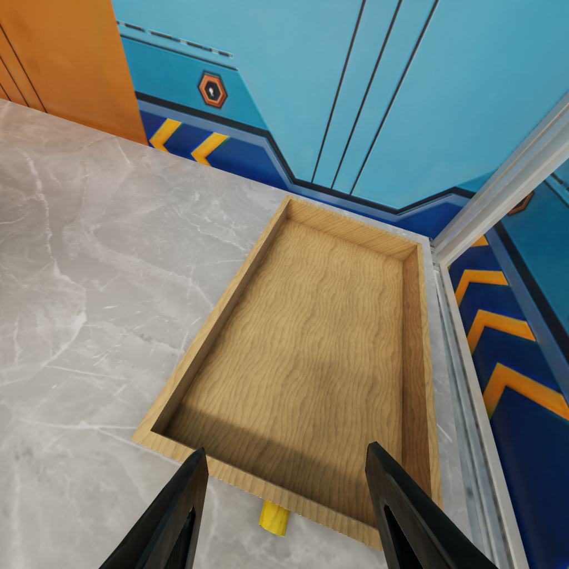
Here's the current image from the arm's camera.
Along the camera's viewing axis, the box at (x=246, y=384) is 0.209 meters out.
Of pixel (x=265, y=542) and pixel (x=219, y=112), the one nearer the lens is pixel (x=265, y=542).
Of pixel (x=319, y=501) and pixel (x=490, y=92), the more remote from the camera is pixel (x=490, y=92).
